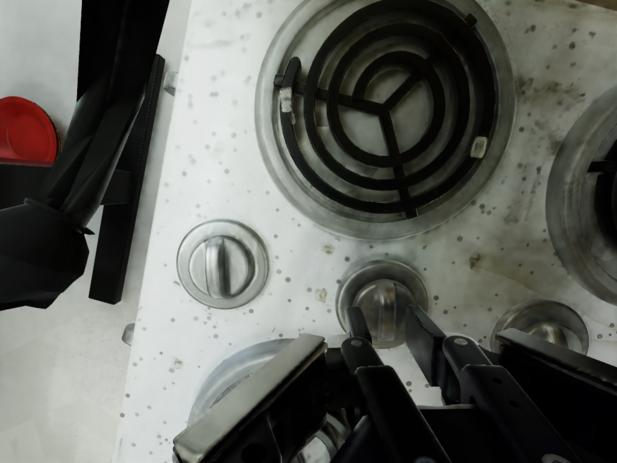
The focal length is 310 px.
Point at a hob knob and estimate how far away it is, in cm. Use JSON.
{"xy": [226, 255], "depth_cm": 16.9}
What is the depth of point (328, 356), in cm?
11.8
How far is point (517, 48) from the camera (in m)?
0.159
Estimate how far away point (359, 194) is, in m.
0.167
